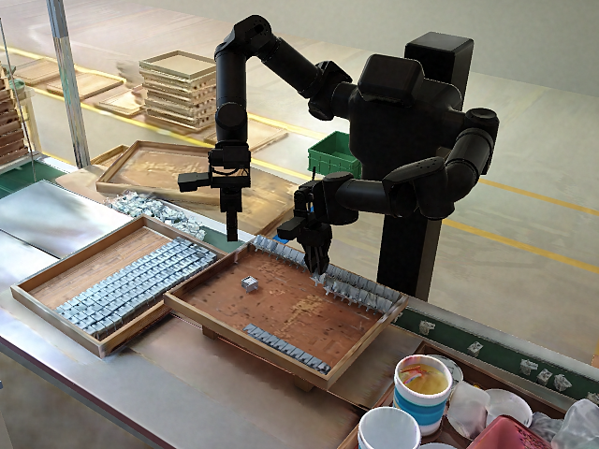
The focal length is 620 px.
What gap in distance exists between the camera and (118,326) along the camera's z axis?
163.7 cm

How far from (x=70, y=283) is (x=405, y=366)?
39.75 inches

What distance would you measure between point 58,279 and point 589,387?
4.879 feet

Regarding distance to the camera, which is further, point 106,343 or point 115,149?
point 115,149

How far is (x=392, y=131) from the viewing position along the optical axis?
64.08 inches

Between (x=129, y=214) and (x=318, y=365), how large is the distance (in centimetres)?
103.2

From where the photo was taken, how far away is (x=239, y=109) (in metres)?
1.462

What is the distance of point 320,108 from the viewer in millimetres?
1730

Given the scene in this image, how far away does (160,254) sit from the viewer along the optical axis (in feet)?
6.181

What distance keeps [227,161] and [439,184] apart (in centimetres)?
48.8

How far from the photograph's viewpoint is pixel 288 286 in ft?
5.524

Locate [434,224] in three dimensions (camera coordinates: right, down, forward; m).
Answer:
(0.451, 0.002, 2.052)

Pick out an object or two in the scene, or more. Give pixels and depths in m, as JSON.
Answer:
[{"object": "plastic bag", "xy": [474, 409], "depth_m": 1.363}]

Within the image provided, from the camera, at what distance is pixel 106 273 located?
1.846 metres

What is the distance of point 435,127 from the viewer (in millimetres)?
1573

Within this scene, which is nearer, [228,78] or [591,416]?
[591,416]

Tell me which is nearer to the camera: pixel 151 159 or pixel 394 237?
pixel 394 237

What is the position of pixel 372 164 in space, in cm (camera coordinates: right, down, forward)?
(20.6, -16.9, 172.8)
